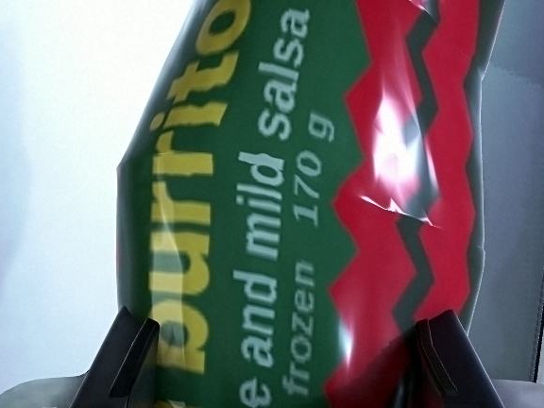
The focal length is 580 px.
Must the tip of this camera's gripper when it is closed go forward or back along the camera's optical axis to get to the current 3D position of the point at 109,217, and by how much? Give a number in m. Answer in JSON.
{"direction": "forward", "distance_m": 0.218}

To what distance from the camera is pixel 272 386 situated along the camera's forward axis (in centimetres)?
8.0

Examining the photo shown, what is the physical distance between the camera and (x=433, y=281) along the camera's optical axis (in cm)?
8.8

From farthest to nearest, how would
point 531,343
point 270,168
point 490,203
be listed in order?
1. point 490,203
2. point 531,343
3. point 270,168

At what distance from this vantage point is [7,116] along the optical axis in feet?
1.001

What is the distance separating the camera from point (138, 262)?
0.289 feet

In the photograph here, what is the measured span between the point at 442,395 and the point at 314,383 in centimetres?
1.7

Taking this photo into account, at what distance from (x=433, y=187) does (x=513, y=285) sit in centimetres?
12.6

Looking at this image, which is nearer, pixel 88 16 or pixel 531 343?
pixel 531 343

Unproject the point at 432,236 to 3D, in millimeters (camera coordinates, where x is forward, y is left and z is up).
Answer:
(89, -25, -5)

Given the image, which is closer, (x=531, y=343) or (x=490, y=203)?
(x=531, y=343)

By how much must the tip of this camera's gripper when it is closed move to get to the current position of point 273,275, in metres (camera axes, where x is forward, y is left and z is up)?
(-0.026, 0.002, 0.011)

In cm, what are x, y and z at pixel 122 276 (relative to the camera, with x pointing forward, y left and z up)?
(9.2, 2.4, -1.1)

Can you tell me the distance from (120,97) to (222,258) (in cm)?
25.9

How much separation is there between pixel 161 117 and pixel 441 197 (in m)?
0.045

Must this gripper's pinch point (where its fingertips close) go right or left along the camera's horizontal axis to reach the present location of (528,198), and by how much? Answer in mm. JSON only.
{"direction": "right", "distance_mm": 84}

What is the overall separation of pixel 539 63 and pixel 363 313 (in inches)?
5.86

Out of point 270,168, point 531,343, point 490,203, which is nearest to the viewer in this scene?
point 270,168

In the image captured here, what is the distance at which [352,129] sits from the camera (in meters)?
0.086

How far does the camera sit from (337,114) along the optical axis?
0.280ft

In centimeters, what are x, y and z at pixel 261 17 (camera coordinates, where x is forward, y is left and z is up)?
(8.6, 0.2, 2.7)

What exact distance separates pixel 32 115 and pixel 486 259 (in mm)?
235

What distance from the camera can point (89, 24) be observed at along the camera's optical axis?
0.313m

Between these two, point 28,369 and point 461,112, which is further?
point 28,369

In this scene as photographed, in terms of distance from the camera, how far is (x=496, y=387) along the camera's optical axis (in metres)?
0.076

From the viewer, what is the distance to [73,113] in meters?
0.315

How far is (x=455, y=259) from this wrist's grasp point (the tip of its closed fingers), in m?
0.034
